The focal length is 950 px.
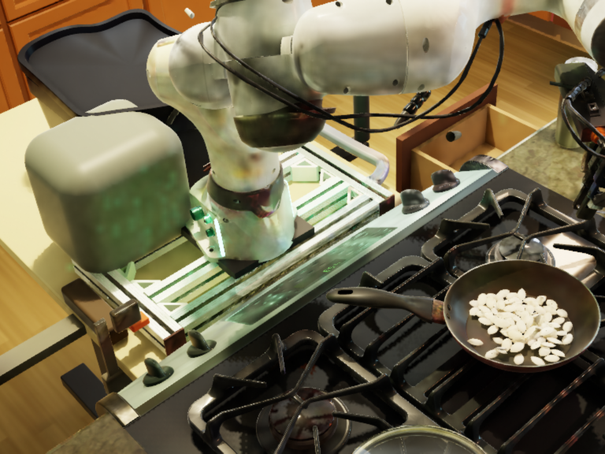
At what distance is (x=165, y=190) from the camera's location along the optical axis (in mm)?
1576

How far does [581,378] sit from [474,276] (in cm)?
20.2

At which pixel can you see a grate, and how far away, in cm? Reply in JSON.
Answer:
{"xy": [459, 225], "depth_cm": 145.2}

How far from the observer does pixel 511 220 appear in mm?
1530

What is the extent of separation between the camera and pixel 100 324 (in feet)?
4.694

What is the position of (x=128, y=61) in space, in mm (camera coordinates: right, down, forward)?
(-318, -302, 1731)

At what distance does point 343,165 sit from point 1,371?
710 millimetres

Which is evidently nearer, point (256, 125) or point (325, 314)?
point (256, 125)

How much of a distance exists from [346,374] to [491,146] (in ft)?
2.803

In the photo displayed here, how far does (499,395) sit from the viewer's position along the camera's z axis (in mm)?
1236

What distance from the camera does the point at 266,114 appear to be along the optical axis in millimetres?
1049

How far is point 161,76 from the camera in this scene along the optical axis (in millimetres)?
1367

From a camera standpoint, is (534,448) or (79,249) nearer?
(534,448)

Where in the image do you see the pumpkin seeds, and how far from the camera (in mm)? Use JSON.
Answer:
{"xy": [499, 315], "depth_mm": 1268}

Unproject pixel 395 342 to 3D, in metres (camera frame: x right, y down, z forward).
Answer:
(0.132, 0.164, 1.345)

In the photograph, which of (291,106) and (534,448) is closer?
(291,106)

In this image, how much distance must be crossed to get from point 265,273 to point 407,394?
407 mm

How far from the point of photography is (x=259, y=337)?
1.371 meters

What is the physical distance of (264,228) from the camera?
1545 millimetres
